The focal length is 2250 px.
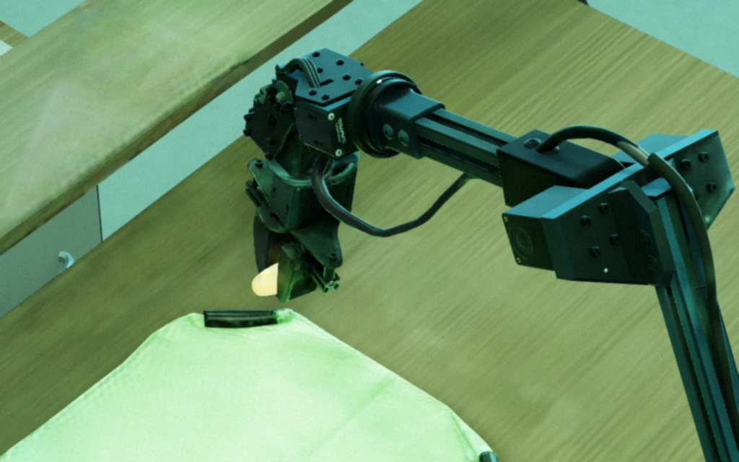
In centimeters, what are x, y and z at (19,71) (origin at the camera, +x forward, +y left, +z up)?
(146.6, 22.7, 10.4)

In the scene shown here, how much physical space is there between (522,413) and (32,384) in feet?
1.023

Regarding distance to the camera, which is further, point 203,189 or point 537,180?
point 203,189

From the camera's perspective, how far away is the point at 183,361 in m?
1.448

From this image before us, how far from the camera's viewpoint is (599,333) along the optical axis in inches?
58.17

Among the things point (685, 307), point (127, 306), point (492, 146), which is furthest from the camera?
point (127, 306)

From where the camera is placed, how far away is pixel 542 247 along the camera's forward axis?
108.5 cm

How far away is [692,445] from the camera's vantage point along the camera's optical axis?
1.407 meters

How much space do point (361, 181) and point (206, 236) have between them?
121 millimetres

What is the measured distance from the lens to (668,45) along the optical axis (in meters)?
1.701

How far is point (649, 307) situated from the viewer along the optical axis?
1.495 meters

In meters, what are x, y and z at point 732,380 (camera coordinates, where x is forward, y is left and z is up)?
(1.103, -0.178, -0.073)

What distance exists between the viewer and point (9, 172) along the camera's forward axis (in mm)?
1393

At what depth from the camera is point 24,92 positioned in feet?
4.758

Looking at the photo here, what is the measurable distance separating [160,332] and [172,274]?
60 mm

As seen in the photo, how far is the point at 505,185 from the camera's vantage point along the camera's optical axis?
45.44 inches

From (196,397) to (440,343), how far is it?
6.48 inches

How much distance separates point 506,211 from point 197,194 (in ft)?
1.657

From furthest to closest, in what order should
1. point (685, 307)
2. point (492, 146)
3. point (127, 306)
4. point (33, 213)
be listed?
point (127, 306) > point (33, 213) > point (492, 146) > point (685, 307)

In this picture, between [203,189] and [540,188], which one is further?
[203,189]

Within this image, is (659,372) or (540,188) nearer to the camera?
(540,188)

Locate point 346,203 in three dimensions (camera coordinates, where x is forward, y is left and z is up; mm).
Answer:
(1388, 14, 17)

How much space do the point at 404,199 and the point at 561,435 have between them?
23.8cm
